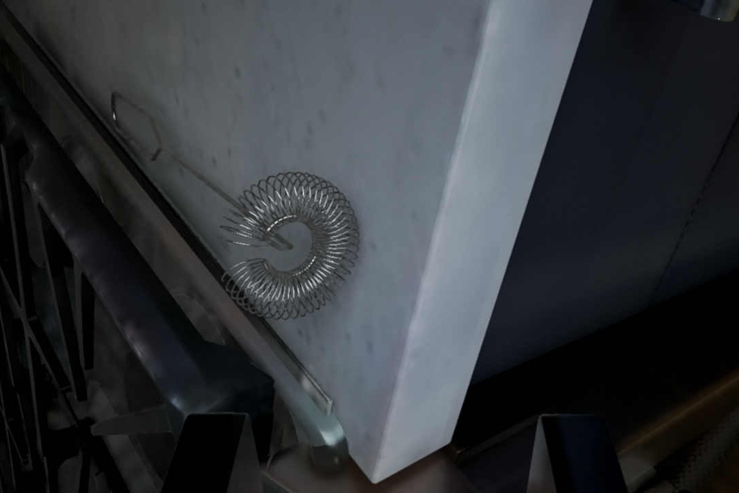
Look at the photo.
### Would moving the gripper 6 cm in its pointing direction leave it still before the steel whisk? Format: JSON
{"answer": true}

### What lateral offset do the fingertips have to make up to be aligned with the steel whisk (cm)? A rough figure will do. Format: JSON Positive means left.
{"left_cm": 3}

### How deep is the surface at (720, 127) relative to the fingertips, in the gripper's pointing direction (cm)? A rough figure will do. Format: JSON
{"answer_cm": 24}

